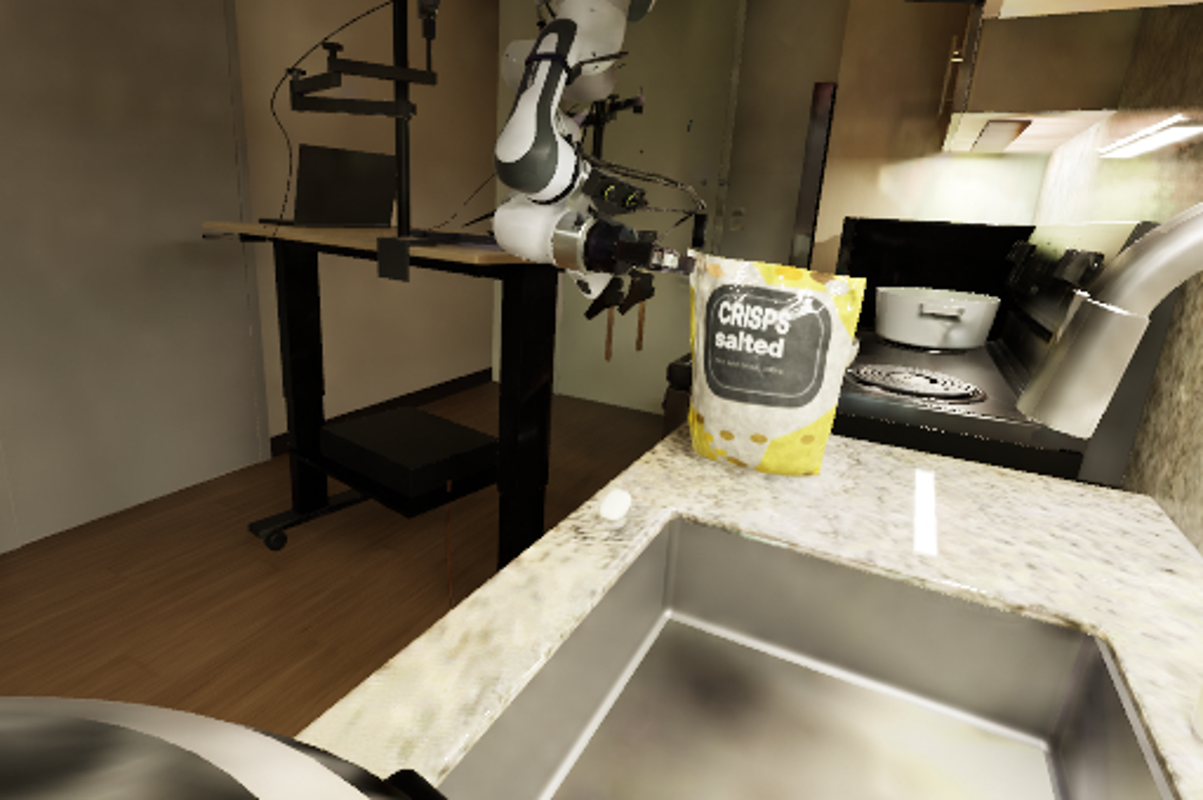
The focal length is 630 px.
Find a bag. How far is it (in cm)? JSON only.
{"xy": [745, 377], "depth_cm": 78.8}
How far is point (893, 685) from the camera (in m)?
0.641
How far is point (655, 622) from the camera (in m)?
0.725
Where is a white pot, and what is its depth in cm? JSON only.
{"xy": [959, 330], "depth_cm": 133.3}
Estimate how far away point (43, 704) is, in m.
0.109
